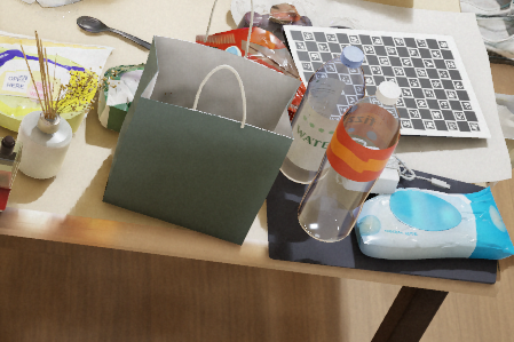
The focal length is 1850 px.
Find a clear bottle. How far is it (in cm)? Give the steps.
Pixel: (360, 156)
Endpoints: (327, 147), (381, 174)
Size in the image = √((381 − 327)² + (174 − 147)²) = 60 px
Real size ≈ 8.1 cm
Distance = focal length × real size ÷ size in the image = 1850 × 8.1 ÷ 60 = 249.8 cm
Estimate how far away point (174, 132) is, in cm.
247.2
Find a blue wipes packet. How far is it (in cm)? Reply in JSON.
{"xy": [453, 216], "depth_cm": 269.1}
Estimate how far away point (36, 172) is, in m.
2.627
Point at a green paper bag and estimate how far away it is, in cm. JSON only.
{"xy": [199, 175], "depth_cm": 253.2}
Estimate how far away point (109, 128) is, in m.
2.725
